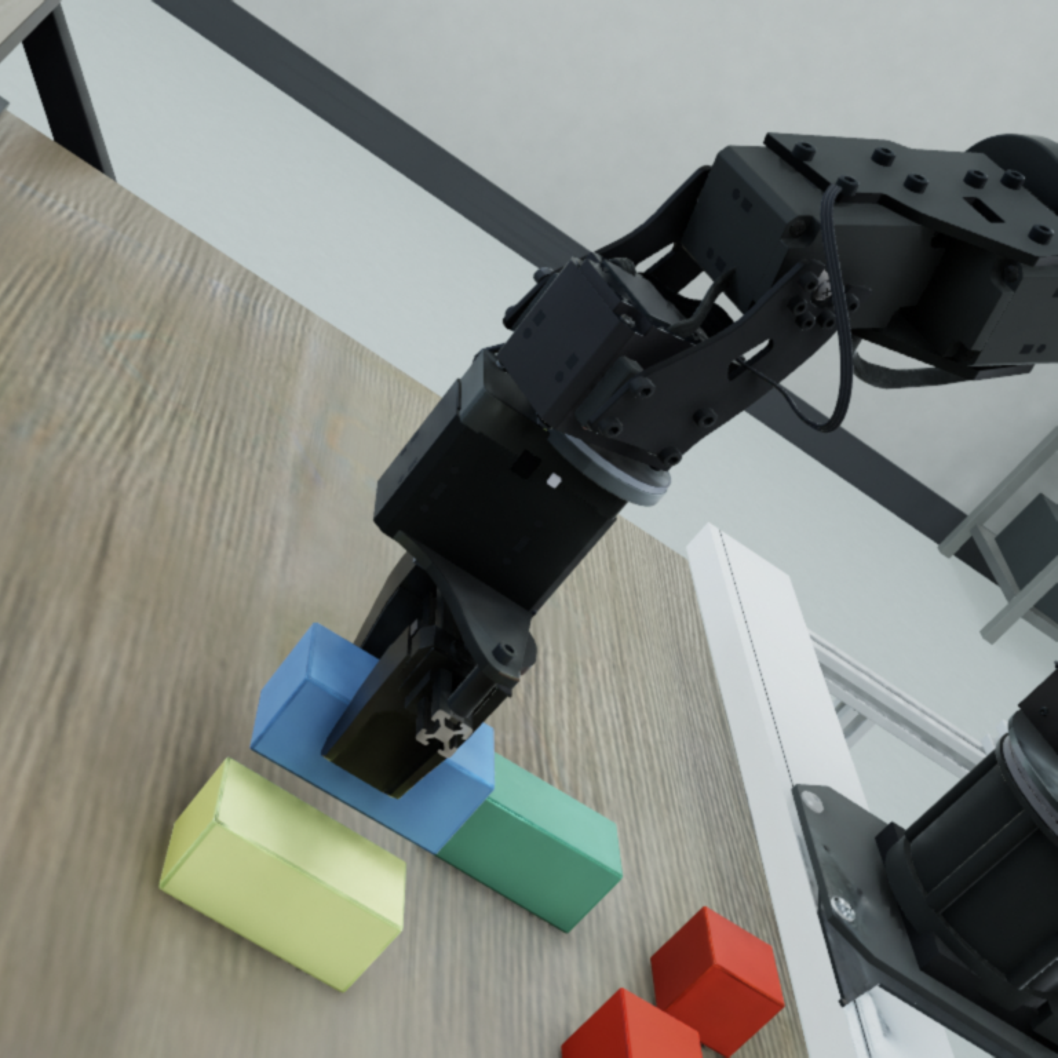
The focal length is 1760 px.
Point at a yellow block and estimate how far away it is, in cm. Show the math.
Position in the image: (324, 915)
Opposite edges: (180, 814), (393, 940)
Size in the image = sqrt((393 - 180)**2 + (940 - 814)**2) = 247 px
Real size ~ 6.7 cm
Distance = focal length * real size / size in the image = 1760 * 6.7 / 247 = 47.7 cm
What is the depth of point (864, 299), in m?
0.401
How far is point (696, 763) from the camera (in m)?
0.730
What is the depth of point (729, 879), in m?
0.669
